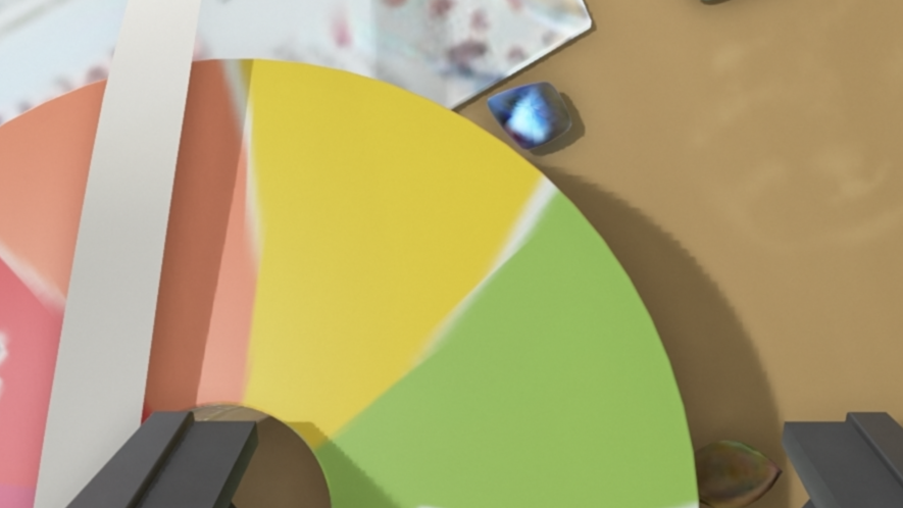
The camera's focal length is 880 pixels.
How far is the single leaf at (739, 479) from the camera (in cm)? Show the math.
Actual size ≈ 1.1 cm
Edge pixels: (735, 441), (743, 507)
Size in the image = √((743 − 735)² + (507 − 441)²) = 66 px
Depth = focal length × actual size / size in the image = 880 × 1.1 / 66 = 14.7 cm
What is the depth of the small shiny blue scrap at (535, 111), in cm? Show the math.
Actual size ≈ 1.1 cm
Edge pixels: (503, 128), (562, 99)
Size in the image = √((562 − 503)² + (128 − 99)²) = 66 px
Depth = focal length × actual size / size in the image = 880 × 1.1 / 66 = 14.7 cm
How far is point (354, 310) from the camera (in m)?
0.111
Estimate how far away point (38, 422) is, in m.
0.111
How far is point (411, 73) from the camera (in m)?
0.156
